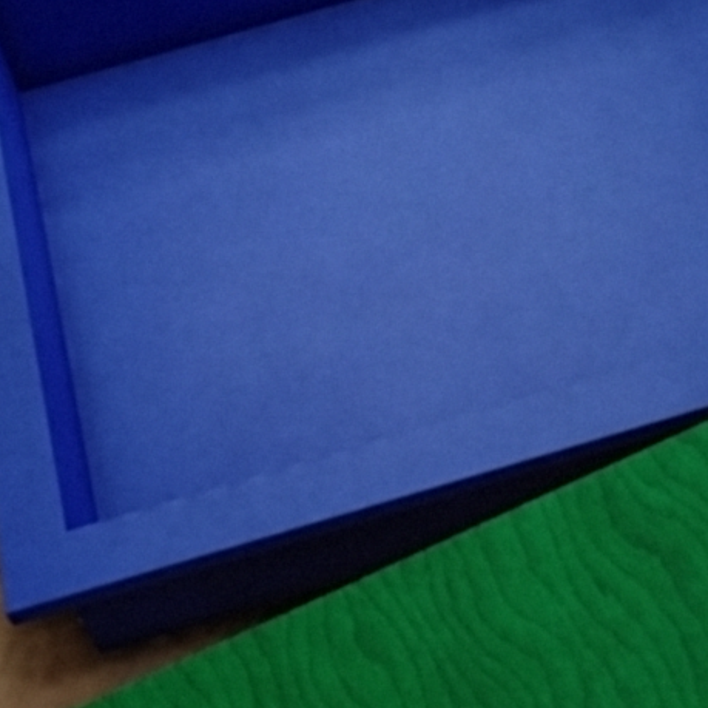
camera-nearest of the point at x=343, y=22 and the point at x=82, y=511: point at x=82, y=511
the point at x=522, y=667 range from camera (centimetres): 48.6
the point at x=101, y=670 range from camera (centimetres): 60.8
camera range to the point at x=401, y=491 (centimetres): 55.3
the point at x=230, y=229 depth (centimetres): 70.2
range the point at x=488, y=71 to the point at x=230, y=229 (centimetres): 12.2
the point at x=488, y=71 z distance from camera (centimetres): 72.8
